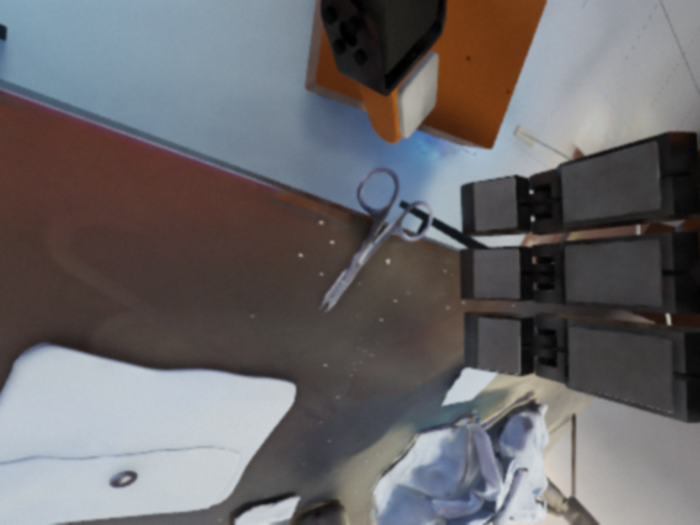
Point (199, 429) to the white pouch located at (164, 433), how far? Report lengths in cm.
~1.8 cm.

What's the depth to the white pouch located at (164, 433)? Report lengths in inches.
~7.4 in.

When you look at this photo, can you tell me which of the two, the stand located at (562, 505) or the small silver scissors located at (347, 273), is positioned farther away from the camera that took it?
The stand.

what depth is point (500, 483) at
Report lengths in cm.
~27.0 cm.

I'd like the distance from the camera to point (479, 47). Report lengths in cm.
~67.9 cm.

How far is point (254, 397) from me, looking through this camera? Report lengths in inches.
~7.7 in.

